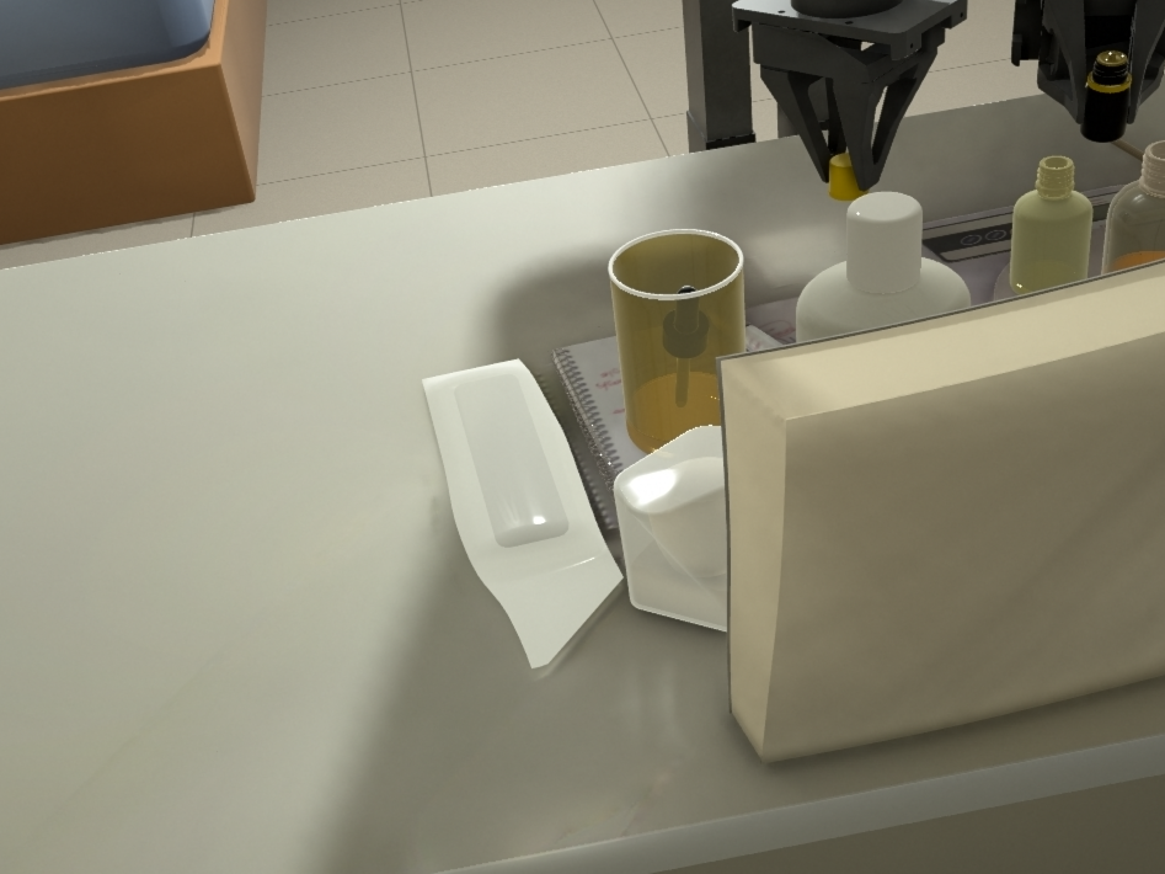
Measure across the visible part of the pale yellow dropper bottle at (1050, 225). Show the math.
Physical size ≈ 3.9 cm
Edge pixels: (1012, 224), (1090, 228)
Size in the image = √((1090 − 1012)² + (228 − 224)²) = 78 px
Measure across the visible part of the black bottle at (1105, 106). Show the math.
Physical size ≈ 5.1 cm
Edge pixels: (1100, 142), (1115, 51)
Size in the image = √((1115 − 1100)² + (142 − 51)²) = 92 px
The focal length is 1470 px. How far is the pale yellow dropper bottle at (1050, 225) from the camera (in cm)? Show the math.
Distance = focal length × physical size ÷ size in the image = 1470 × 3.9 ÷ 78 = 73.5 cm
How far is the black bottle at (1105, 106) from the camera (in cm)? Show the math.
Distance = focal length × physical size ÷ size in the image = 1470 × 5.1 ÷ 92 = 81.5 cm
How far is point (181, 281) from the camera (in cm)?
101.4
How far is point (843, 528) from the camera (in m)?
0.44
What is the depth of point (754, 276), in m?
0.93
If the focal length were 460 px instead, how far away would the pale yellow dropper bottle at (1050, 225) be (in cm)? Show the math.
Distance = focal length × physical size ÷ size in the image = 460 × 3.9 ÷ 78 = 23.0 cm
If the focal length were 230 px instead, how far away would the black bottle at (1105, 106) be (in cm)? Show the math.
Distance = focal length × physical size ÷ size in the image = 230 × 5.1 ÷ 92 = 12.8 cm
